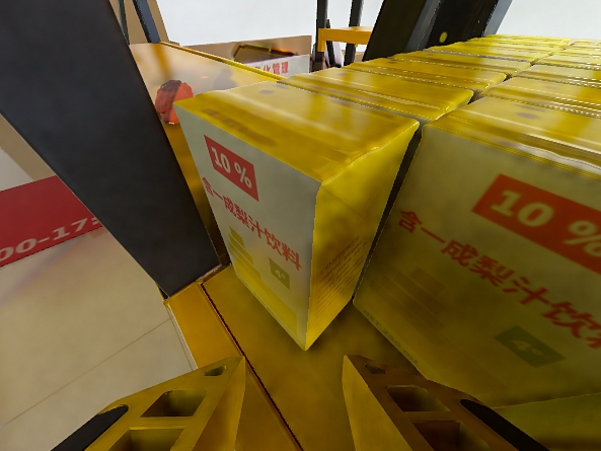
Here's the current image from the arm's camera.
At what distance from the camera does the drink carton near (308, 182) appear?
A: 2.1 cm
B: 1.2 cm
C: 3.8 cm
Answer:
C
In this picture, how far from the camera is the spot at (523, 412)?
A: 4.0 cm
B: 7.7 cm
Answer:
B
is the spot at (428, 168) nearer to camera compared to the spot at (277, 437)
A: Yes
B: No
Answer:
A
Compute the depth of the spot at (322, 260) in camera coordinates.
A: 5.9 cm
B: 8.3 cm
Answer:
A
